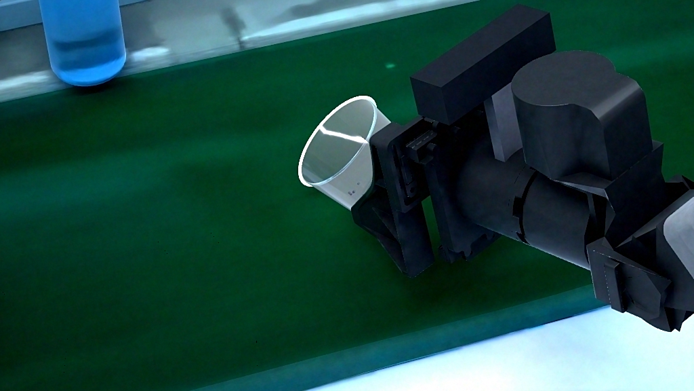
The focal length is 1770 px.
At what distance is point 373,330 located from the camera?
1107 mm

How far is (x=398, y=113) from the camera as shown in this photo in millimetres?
1245

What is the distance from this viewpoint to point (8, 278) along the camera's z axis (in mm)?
1143

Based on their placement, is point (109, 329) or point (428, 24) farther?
point (428, 24)

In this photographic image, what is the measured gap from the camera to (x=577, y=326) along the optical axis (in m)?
1.080

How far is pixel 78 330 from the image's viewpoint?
3.647 ft

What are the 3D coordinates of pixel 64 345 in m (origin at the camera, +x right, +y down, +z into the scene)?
(-0.176, 0.093, 1.103)

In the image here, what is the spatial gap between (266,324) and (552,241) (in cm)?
20.9

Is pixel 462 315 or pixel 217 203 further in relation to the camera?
pixel 217 203

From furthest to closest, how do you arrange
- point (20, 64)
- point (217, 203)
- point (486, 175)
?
point (20, 64)
point (217, 203)
point (486, 175)

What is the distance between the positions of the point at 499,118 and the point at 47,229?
33.4 centimetres

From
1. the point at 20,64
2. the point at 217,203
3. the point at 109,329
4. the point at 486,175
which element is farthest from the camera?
the point at 20,64

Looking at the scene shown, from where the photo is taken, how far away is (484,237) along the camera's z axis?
1.085 meters

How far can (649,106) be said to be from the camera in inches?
49.02

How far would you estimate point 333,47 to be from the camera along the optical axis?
51.01 inches

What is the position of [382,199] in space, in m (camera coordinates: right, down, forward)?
(0.022, 0.003, 1.099)

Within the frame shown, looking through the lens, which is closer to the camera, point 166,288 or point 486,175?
point 486,175

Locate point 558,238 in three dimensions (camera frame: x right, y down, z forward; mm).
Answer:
(118, 24, 994)

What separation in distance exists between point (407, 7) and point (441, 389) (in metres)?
0.368

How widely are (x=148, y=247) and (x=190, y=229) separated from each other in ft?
0.102

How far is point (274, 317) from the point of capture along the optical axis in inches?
43.95

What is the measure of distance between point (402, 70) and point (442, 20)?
6.3cm

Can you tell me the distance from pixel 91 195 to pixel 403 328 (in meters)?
0.240
